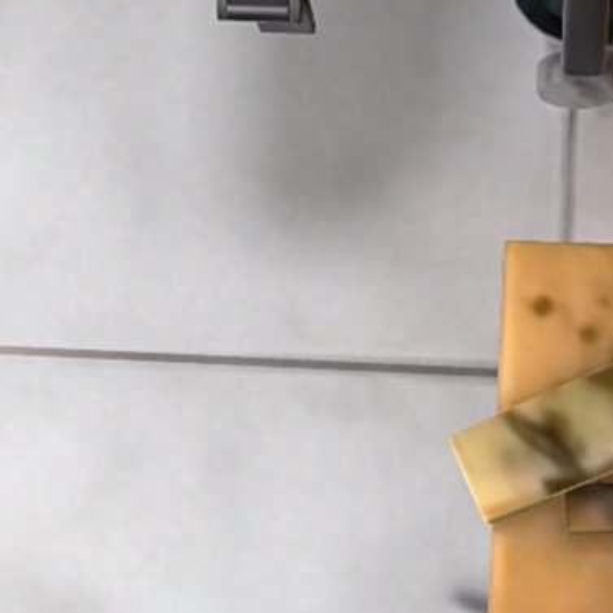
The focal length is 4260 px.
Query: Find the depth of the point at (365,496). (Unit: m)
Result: about 2.47 metres
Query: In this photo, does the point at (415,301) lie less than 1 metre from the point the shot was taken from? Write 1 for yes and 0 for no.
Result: 0
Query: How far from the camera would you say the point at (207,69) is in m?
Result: about 2.55 metres
